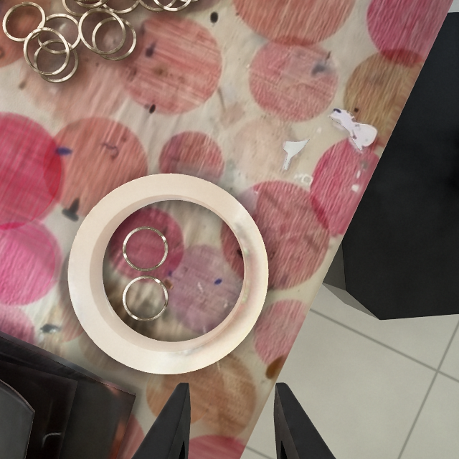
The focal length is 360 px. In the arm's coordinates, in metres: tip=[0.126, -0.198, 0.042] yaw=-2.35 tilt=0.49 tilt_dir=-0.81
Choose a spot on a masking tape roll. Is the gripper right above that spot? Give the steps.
Masking tape roll: at (230, 210)
Going straight down, the gripper lands at: (228, 339)
Error right in the picture ≈ 0.001 m
Error up in the picture ≈ 0.064 m
Picture right, in the arm's axes = (cos(yaw), sin(yaw)) = (cos(-2.35), sin(-2.35)) = (-0.703, -0.711)
Picture up, in the arm's axes = (-sin(yaw), cos(yaw)) = (0.711, -0.703)
Move = error right × picture right + error up × picture up = 0.001 × (-0.703, -0.711) + 0.064 × (0.711, -0.703) = (0.045, -0.046) m
Goal = tip + move = (0.126, -0.198) + (0.045, -0.046) = (0.171, -0.244) m
Distance to move = √(0.045² + (-0.046)²) = 0.064 m
Lined up (within 0.02 m)? 0.064 ≥ 0.02, so no
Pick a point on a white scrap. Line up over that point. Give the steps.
White scrap: at (361, 138)
Going straight down, the gripper lands at: (228, 339)
Error right in the picture ≈ 0.074 m
Error up in the picture ≈ 0.107 m
Picture right, in the arm's axes = (cos(yaw), sin(yaw)) = (cos(-2.35), sin(-2.35)) = (-0.703, -0.711)
Picture up, in the arm's axes = (-sin(yaw), cos(yaw)) = (0.711, -0.703)
Move = error right × picture right + error up × picture up = 0.074 × (-0.703, -0.711) + 0.107 × (0.711, -0.703) = (0.024, -0.128) m
Goal = tip + move = (0.126, -0.198) + (0.024, -0.128) = (0.150, -0.326) m
Distance to move = √(0.024² + (-0.128)²) = 0.130 m
Lined up before the move (within 0.02 m)? 0.130 ≥ 0.02, so no
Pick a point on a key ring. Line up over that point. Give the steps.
Key ring: at (69, 77)
Going straight down, the gripper lands at: (228, 339)
Error right in the picture ≈ -0.088 m
Error up in the picture ≈ 0.141 m
Picture right, in the arm's axes = (cos(yaw), sin(yaw)) = (cos(-2.35), sin(-2.35)) = (-0.703, -0.711)
Picture up, in the arm's axes = (-sin(yaw), cos(yaw)) = (0.711, -0.703)
Move = error right × picture right + error up × picture up = -0.088 × (-0.703, -0.711) + 0.141 × (0.711, -0.703) = (0.162, -0.037) m
Goal = tip + move = (0.126, -0.198) + (0.162, -0.037) = (0.288, -0.235) m
Distance to move = √(0.162² + (-0.037)²) = 0.166 m
Lined up before the move (within 0.02 m)? 0.166 ≥ 0.02, so no
